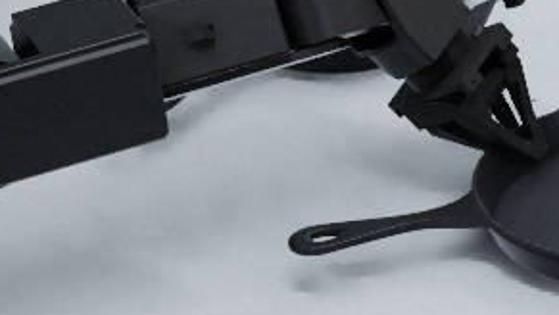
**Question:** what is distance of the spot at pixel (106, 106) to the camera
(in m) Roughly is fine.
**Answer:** 2.1m

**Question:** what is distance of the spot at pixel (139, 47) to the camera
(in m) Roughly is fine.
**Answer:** 2.1m

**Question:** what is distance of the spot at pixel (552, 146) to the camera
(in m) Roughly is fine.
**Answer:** 2.3m

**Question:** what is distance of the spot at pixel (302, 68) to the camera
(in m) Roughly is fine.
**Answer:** 2.5m

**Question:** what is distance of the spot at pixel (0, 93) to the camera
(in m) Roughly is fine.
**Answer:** 2.1m

